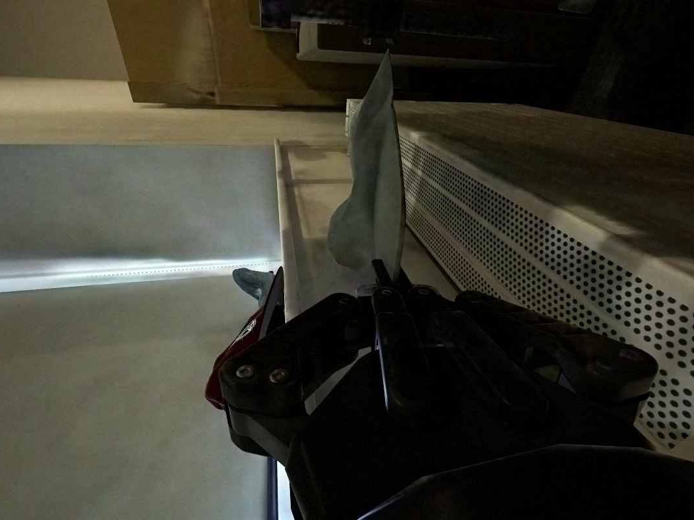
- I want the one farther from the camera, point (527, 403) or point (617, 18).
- Point (617, 18).
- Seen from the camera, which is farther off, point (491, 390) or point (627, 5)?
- Point (627, 5).
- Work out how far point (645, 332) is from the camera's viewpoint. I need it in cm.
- 15.4 centimeters.
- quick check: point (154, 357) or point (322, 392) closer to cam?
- Point (322, 392).
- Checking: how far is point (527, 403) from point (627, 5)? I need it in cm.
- 103.3 centimeters.
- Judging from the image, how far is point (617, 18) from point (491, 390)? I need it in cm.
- 103.6 centimeters.
